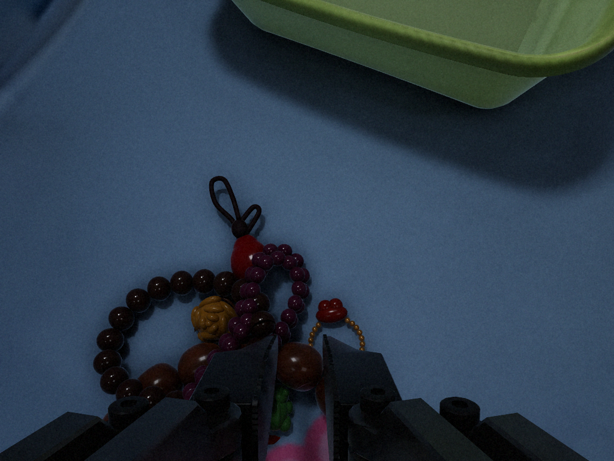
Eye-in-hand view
The range from the camera to point (512, 438) is 58 mm.
The range from the camera to the dark purple bead bracelet at (268, 259) is 178 mm.
The range from the camera to the red charm at (251, 245) is 186 mm.
The range from the camera to the dark brown bead bracelet at (139, 300) is 184 mm.
